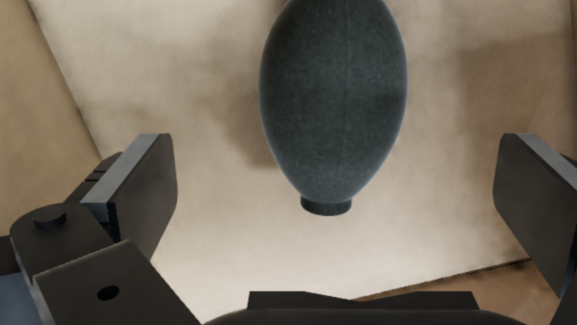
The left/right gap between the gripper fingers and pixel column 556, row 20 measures 4 in to the right.
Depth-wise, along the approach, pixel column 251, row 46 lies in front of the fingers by 3 in.
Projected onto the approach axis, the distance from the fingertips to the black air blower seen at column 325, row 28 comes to 1 in.
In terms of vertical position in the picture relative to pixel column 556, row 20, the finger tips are further down.
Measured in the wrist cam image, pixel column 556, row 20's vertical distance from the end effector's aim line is 1 in up.
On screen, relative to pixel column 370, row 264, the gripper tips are higher.
